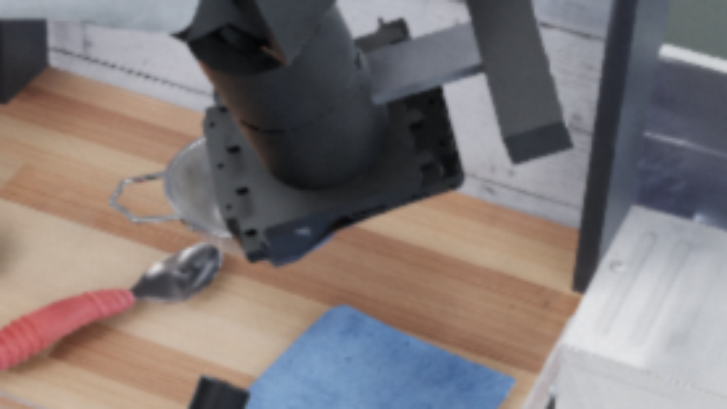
1. What's the camera's distance to the spoon at (186, 282)? Round it.
Its depth is about 108 cm.
2. From where this photo was taken, how far away is the blue cloth at (347, 399)? Round it.
The camera is 102 cm from the blue cloth at (347, 399).
3. I need to know if the spot at pixel (118, 313) is closer than 180 cm to the camera.
Yes.
4. Please give distance of the spot at pixel (84, 293) from the spot at pixel (84, 11). Round it.
Approximately 38 cm.
